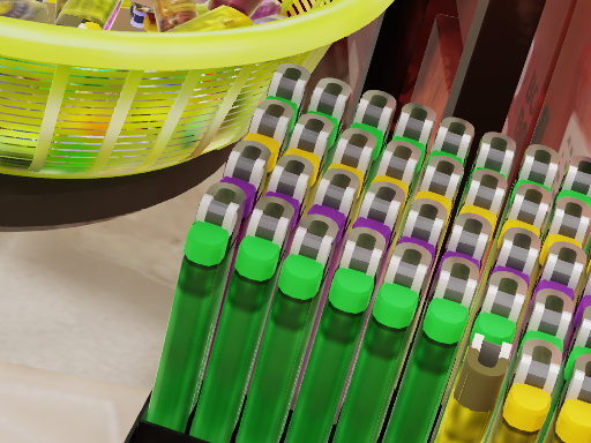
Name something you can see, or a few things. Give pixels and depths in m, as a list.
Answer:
- green lighter (329, 342): 0.473 m
- yellow-green plastic basket (192, 51): 0.809 m

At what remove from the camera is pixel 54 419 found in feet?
1.812

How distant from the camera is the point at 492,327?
46.4cm

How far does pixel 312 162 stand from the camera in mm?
510

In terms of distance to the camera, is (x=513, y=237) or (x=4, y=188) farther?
(x=4, y=188)

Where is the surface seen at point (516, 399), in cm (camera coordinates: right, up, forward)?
(5.1, -4.1, 44.2)

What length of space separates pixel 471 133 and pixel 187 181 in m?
0.429

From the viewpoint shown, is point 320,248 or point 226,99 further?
point 226,99

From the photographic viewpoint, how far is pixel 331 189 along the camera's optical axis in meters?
0.491

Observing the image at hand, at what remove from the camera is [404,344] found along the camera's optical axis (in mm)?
474

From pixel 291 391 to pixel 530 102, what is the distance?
0.702 meters

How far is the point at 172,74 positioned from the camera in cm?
83.4

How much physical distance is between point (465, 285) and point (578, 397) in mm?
42

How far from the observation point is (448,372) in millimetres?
474

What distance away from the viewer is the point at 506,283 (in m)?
0.476

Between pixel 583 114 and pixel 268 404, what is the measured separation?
1.917 ft

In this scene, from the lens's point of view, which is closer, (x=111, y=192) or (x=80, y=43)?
(x=80, y=43)

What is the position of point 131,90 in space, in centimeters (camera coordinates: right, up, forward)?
(-7.1, 5.6, 83.1)
